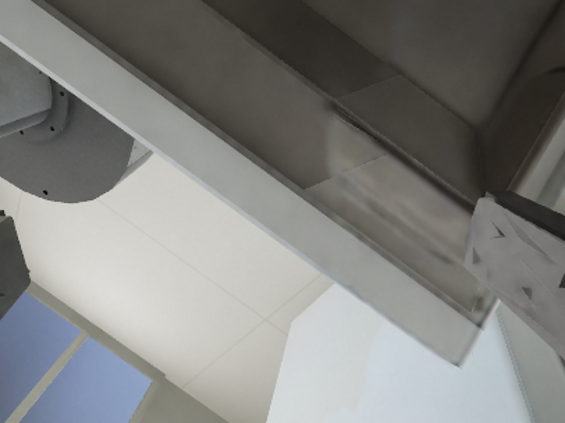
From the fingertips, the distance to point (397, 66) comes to 275 millimetres.
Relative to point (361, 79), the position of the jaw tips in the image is lower.
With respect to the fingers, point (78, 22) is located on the left.
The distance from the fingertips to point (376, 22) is 285 millimetres.
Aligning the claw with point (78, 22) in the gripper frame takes 113 millimetres to the left and 51 millimetres up.
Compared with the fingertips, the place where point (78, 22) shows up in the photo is higher.
